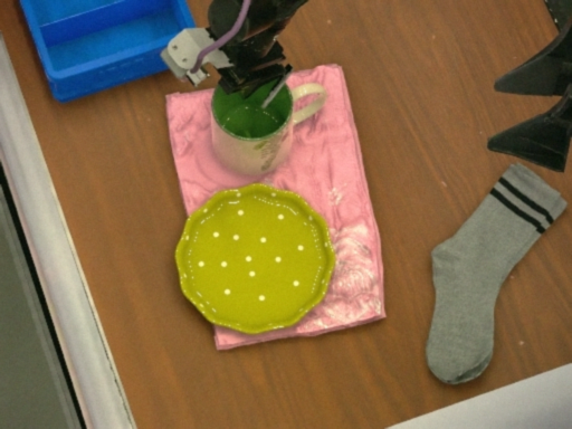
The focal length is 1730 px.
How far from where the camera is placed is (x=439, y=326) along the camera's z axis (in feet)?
7.046

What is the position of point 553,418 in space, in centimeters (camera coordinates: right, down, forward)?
(19.8, 15.1, 127.8)

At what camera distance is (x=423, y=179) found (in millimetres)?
2233

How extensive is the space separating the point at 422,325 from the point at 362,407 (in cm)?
13.1

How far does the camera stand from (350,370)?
2.132 meters

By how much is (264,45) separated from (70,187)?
34.7 centimetres

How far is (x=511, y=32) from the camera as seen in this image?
2.318 m

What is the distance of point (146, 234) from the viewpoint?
2197 millimetres

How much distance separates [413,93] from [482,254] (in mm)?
243

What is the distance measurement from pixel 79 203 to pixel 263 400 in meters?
0.351

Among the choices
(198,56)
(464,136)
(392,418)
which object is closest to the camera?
(198,56)

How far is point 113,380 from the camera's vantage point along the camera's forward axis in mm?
2136

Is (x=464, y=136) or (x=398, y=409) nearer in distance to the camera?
(x=398, y=409)

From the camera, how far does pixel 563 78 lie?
1795mm

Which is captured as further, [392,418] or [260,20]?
[392,418]

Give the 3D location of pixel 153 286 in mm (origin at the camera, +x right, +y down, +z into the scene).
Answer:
(-166, 90, 2170)

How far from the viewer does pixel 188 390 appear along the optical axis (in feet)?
6.950
